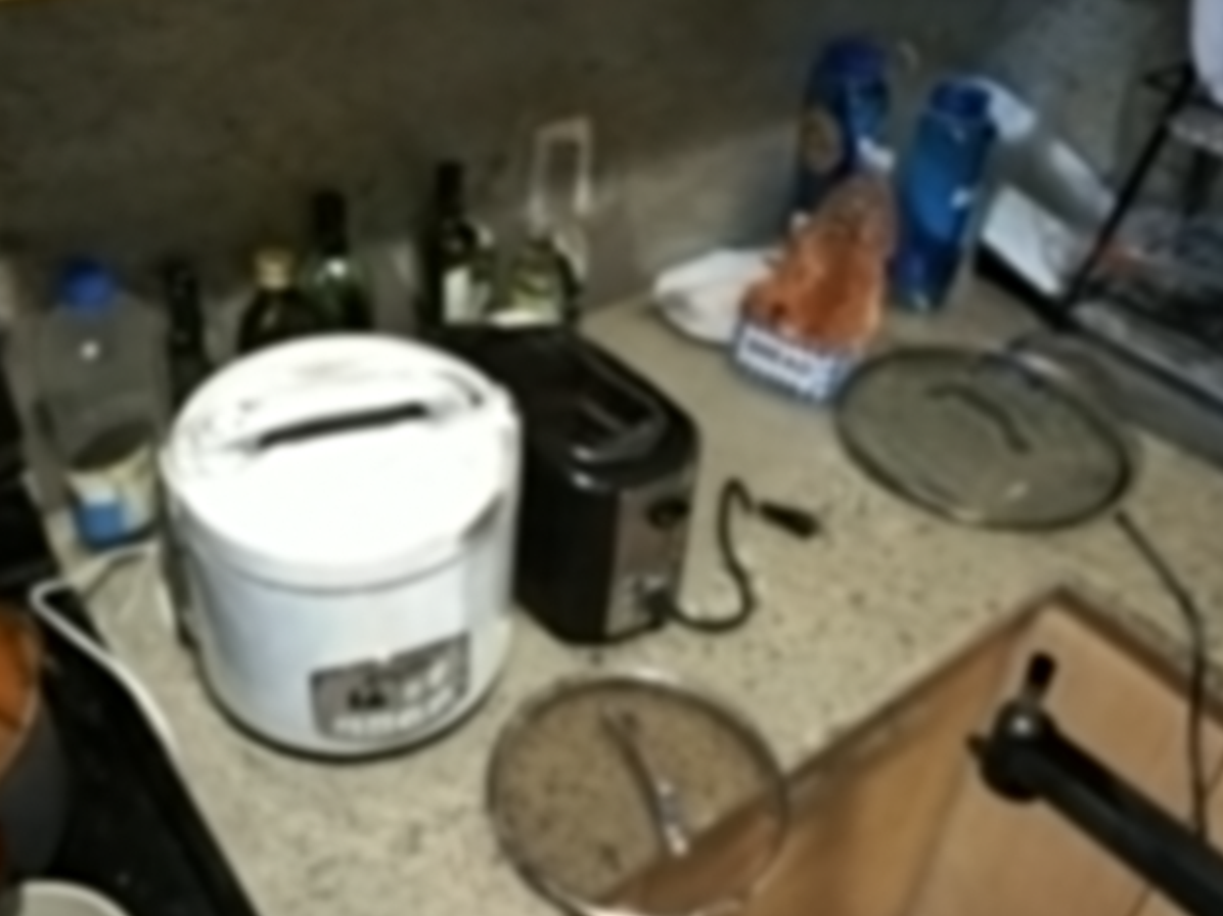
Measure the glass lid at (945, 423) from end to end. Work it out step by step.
Actual span ~ 30.7 cm
Endpoints: (839, 388), (1126, 484)
Span in the image = sqrt((1126 - 839)**2 + (484 - 388)**2) = 303 px
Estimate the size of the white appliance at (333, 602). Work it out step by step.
Actual span ~ 32.5 cm
Endpoints: (329, 753), (342, 334)
Span in the image = sqrt((342 - 329)**2 + (753 - 334)**2) = 419 px
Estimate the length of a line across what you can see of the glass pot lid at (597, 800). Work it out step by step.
Actual span ~ 22.7 cm
Endpoints: (489, 800), (788, 800)
Span in the image = 788 - 489 = 299 px
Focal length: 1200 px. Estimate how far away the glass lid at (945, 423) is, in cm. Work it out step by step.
Depth = focal length * actual span / span in the image = 1200 * 30.7 / 303 = 121.6 cm
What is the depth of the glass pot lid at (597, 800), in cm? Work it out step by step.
Depth = focal length * actual span / span in the image = 1200 * 22.7 / 299 = 91.1 cm
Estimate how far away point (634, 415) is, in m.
1.010
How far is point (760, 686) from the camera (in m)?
1.028
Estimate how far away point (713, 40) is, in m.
1.382
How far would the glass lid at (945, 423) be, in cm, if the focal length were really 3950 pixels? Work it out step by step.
Depth = focal length * actual span / span in the image = 3950 * 30.7 / 303 = 400.2 cm
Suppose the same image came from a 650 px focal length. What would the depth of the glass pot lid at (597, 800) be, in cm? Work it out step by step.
Depth = focal length * actual span / span in the image = 650 * 22.7 / 299 = 49.3 cm
